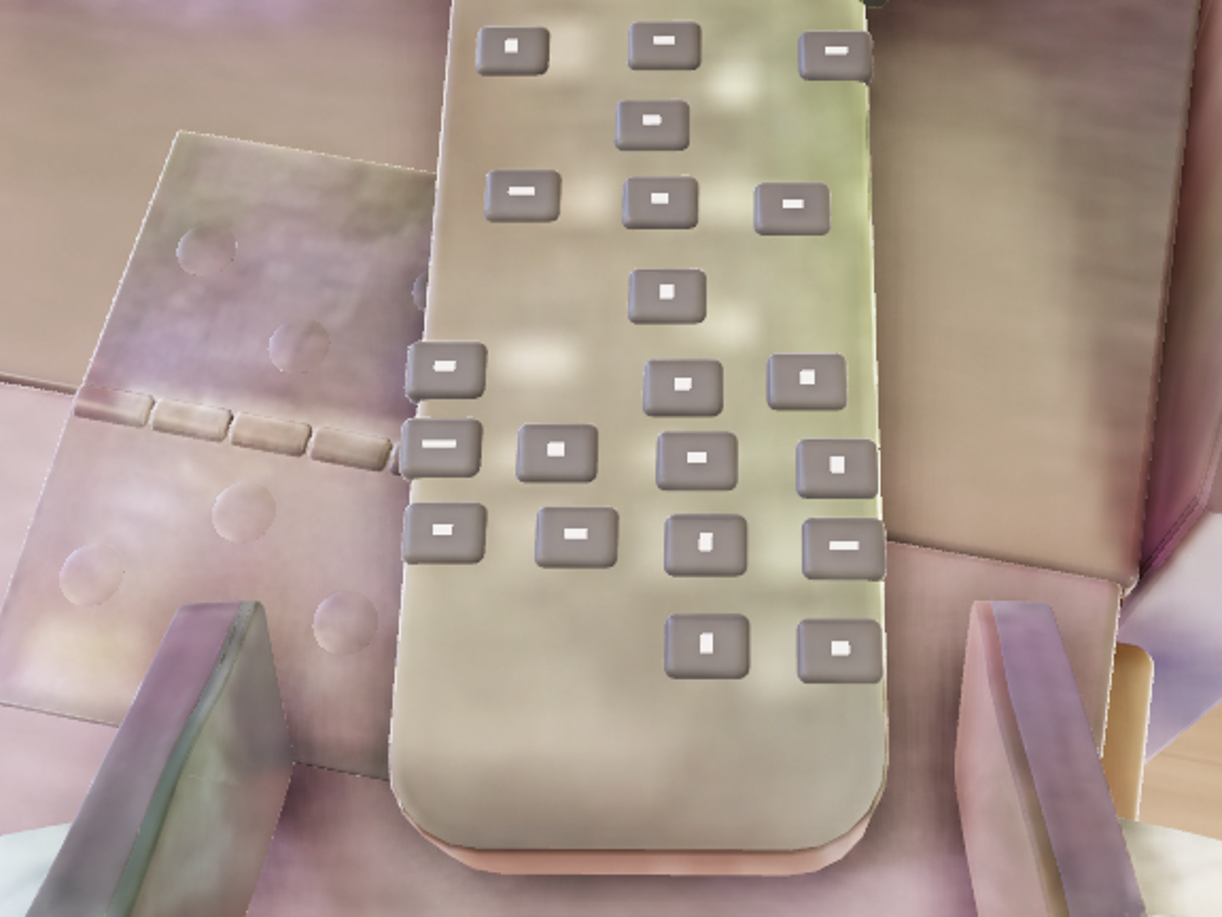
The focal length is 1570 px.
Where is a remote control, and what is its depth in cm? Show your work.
Pixel: (601, 584)
Edge pixels: (400, 437), (877, 437)
Apparent span = 877 − 400 = 477 px
Real span ≈ 4.1 cm
Distance = focal length × real span ÷ apparent span = 1570 × 4.1 ÷ 477 = 13.5 cm
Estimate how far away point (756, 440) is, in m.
0.137
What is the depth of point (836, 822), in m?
0.125
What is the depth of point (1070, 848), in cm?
11.1
